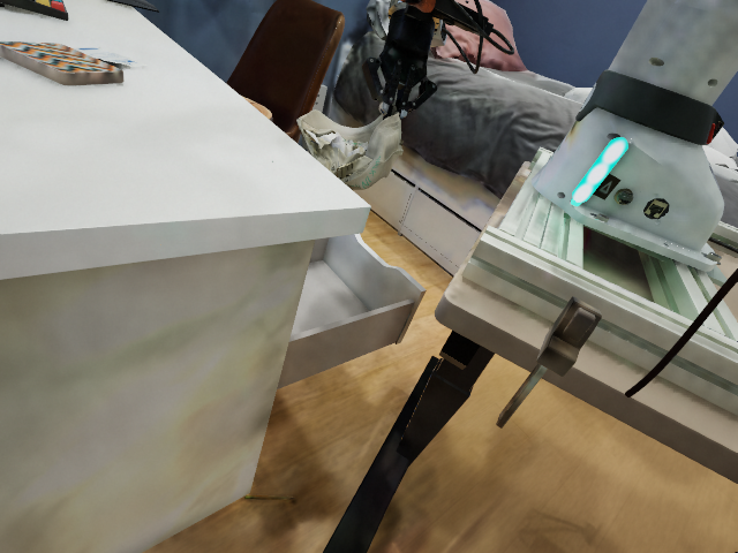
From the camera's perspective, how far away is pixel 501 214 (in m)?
0.513

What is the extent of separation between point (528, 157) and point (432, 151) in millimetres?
421

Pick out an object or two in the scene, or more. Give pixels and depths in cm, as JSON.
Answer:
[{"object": "grey beige soft cap", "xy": [345, 156], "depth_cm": 61.3}, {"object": "zigzag patterned container", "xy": [37, 57], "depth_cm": 44.2}, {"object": "white sachet", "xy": [113, 57], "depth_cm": 56.3}]

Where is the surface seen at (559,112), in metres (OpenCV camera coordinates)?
(0.714, -0.615, 1.460)

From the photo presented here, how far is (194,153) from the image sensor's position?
15.50 inches

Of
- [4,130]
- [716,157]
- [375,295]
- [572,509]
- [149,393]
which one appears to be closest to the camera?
[4,130]

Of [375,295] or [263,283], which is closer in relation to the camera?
[263,283]

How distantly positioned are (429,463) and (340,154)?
0.837 metres

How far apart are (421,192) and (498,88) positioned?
543 mm

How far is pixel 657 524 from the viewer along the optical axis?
109.1 cm

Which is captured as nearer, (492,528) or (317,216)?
(317,216)

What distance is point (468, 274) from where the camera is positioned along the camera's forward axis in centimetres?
34.2

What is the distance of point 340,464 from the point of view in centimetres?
96.6

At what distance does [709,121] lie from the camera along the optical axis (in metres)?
0.400

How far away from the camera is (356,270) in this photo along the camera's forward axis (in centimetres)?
94.0

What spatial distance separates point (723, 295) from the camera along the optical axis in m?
0.194

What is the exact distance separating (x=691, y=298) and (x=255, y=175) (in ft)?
1.412

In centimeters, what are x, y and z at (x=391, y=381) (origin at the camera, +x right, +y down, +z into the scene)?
(7.1, 33.3, 122.9)
